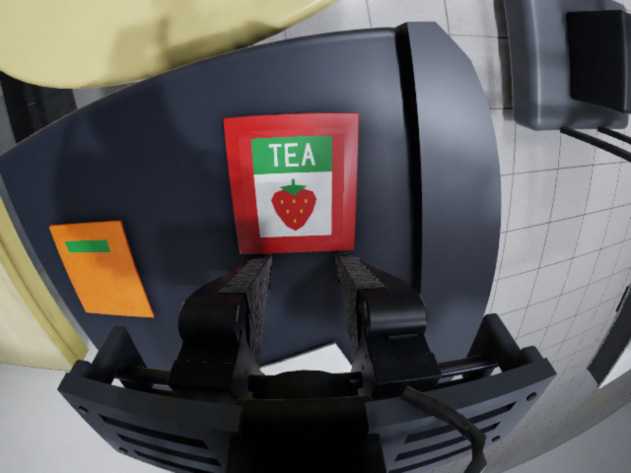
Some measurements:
Q1. What does the red sachet at pixel [315, 202] measure across? In m, please. Roughly is fine.
A1. 0.06 meters

Q2. How far is the orange sachet at pixel [109, 266] from where the picture was taken? In m, please. Roughly is fine.
A2. 0.17 meters

Q3. What's the spatial distance between the red sachet at pixel [315, 202] and the orange sachet at pixel [109, 266]? In m, please. Roughly is fine.
A3. 0.14 meters

